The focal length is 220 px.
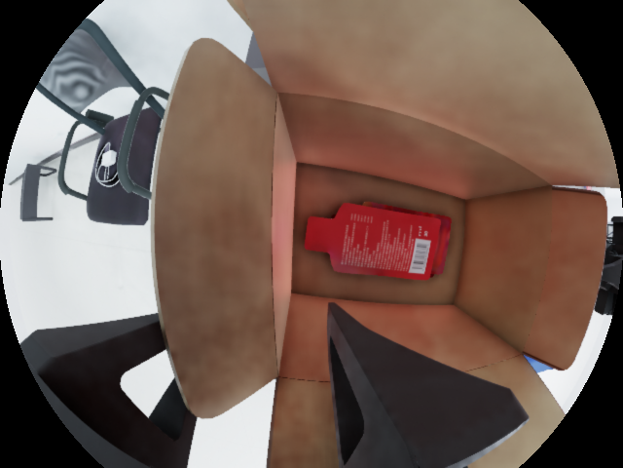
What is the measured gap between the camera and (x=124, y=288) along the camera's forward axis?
1003 millimetres

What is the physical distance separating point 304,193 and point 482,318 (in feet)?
0.80

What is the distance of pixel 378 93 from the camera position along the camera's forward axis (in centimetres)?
7.8

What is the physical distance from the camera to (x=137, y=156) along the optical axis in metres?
0.54

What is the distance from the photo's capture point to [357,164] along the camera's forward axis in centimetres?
19.3

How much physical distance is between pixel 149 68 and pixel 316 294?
101.0 centimetres

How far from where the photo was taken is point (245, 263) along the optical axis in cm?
7.8

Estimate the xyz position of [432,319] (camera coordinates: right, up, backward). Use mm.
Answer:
(128, -90, -190)

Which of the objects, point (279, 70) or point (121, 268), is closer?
point (279, 70)

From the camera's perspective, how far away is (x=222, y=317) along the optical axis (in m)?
0.07

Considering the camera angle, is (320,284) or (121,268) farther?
(121,268)

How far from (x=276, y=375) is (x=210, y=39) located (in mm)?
153

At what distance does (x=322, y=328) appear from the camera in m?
0.16

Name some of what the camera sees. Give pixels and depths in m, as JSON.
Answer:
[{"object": "black chair", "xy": [129, 138], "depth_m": 0.365}, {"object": "red sachet", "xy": [362, 237], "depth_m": 0.200}]

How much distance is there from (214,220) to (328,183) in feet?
0.56

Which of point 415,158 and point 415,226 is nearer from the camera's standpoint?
point 415,158

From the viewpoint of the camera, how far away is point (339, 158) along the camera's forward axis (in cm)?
18.6

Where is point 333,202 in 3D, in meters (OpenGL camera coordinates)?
(0.023, 0.033, -0.222)
